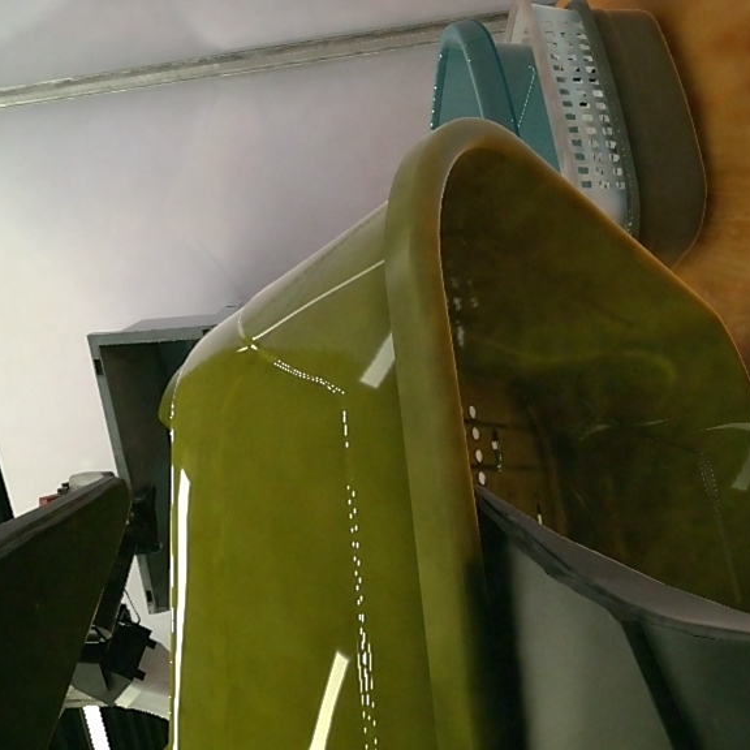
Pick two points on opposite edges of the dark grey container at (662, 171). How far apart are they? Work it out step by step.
Real size ≈ 21.0 cm
Opposite edges: (613, 9), (681, 257)
Size in the image = √((681 − 613)² + (257 − 9)²) = 257 px
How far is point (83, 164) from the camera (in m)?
0.850
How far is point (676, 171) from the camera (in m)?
0.413
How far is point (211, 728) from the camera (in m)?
0.182
